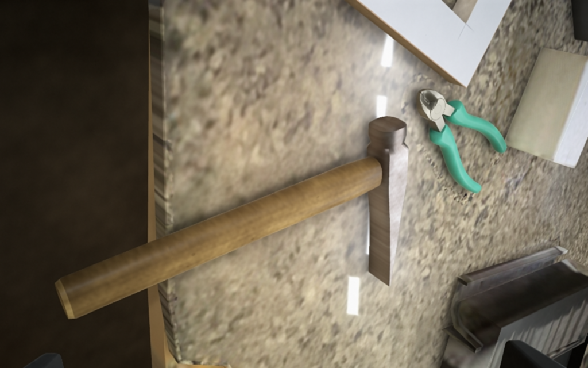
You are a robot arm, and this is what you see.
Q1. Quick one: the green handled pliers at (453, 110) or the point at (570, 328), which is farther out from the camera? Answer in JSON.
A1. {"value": "point at (570, 328)"}

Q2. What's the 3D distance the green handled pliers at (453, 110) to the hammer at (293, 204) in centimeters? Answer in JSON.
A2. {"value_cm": 17.8}

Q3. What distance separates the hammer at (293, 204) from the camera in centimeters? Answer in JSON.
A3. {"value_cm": 37.3}

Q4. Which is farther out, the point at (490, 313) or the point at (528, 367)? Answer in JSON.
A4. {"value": "point at (490, 313)"}

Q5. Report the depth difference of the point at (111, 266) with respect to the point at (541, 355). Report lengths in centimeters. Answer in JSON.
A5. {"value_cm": 21.4}

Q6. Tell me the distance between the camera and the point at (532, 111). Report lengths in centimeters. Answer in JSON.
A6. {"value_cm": 52.9}

